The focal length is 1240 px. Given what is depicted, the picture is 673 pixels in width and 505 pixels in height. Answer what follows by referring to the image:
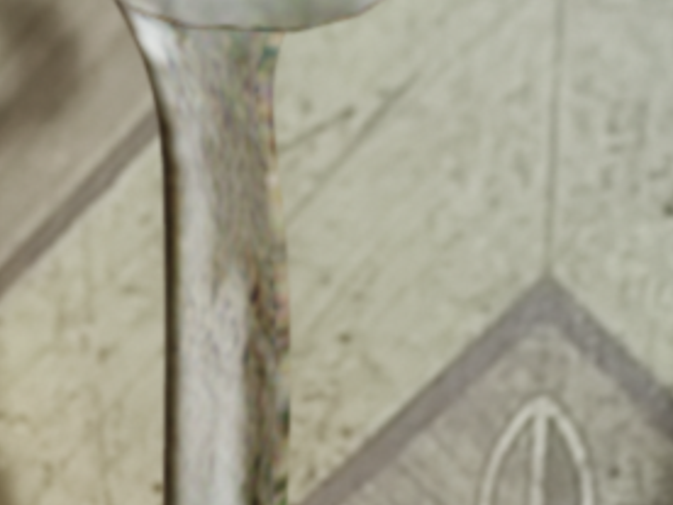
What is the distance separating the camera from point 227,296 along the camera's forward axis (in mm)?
90

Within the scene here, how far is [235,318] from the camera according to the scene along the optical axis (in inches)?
3.56

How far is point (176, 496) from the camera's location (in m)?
0.094

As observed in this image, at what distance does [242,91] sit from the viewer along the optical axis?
86 mm

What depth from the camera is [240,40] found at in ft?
0.280

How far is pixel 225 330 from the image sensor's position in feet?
0.297

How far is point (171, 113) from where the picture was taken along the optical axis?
0.282ft

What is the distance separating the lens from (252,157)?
0.087 m

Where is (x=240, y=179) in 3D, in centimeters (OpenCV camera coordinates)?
(-0.7, -0.5, 8.8)

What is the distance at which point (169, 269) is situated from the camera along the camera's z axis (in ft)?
0.293
